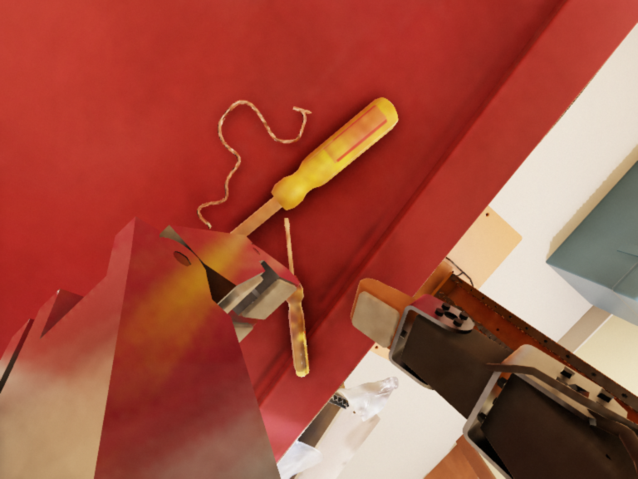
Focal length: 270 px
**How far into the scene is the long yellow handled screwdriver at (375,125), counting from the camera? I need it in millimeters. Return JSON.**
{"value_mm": 154}

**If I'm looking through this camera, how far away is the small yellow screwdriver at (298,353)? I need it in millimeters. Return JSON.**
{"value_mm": 197}

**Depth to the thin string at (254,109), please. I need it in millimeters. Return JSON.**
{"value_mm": 158}

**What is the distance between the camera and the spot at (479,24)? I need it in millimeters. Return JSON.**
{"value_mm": 166}

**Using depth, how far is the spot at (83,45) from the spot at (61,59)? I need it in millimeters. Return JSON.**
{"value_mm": 14}

